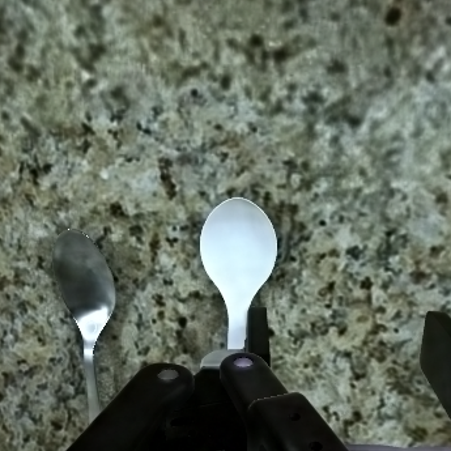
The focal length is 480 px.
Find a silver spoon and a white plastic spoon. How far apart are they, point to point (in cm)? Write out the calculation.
Silver spoon: pixel (92, 277), depth ≈ 24.6 cm
White plastic spoon: pixel (229, 238), depth ≈ 23.4 cm
Gap across the image ≈ 7.3 cm
Depth gap = 24.6 - 23.4 = 1.2 cm
Total distance = √(gap across the image² + depth gap²) = √(7.3² + 1.2²) = 7.4 cm
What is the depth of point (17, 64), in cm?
22.0
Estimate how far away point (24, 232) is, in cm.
24.3
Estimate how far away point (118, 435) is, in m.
0.094
